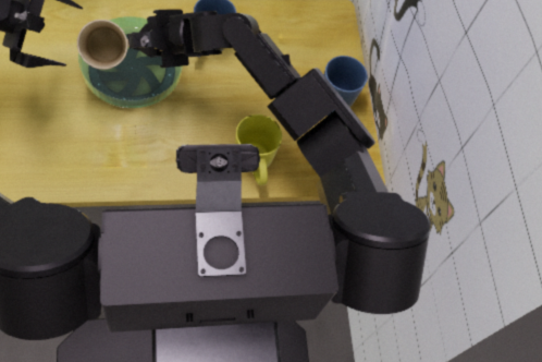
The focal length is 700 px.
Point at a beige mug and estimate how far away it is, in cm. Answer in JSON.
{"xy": [105, 39], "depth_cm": 134.2}
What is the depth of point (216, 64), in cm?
148.9
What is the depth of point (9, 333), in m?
0.771
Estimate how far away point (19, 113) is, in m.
1.358
